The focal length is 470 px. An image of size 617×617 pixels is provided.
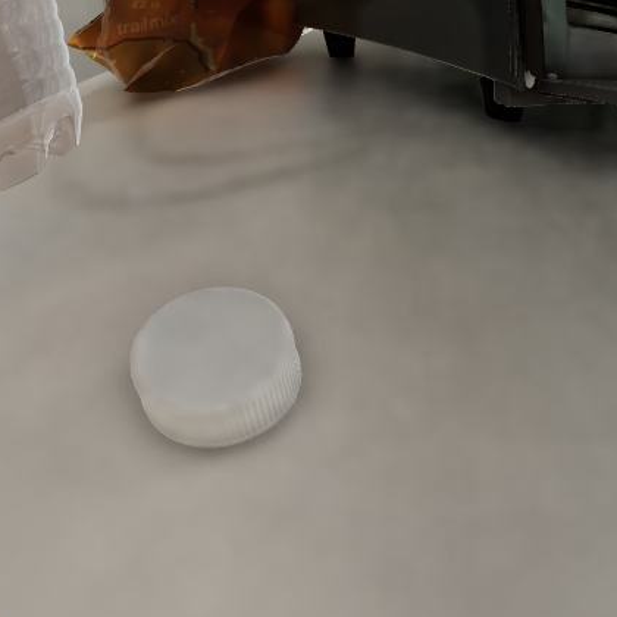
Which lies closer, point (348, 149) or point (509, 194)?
point (509, 194)

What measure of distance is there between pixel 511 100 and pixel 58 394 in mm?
174

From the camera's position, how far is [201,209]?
0.134 meters

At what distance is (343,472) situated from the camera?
68 millimetres

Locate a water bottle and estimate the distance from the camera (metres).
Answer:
[0,37], 0.099 metres

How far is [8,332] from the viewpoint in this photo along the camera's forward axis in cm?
9.8

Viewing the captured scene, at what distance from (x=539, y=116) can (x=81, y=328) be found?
208 mm

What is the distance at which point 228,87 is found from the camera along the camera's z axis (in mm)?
251

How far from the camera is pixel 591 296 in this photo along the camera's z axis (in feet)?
0.312

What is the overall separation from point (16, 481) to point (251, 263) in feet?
0.228

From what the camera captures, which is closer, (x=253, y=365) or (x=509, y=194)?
(x=253, y=365)

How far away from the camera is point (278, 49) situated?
294 mm

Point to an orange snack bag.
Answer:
(201, 8)

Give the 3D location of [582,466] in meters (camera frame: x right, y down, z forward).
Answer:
(0.044, 0.024, 0.064)

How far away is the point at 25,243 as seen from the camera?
0.433 feet

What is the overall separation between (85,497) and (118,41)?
31.2cm

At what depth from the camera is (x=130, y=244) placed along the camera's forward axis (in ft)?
0.402

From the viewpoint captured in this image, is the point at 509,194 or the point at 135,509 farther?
the point at 509,194

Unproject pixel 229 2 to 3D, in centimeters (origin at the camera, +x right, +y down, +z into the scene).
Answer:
(-4.4, -19.1, 24.9)

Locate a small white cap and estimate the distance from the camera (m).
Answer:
[228, 350], 0.074 m
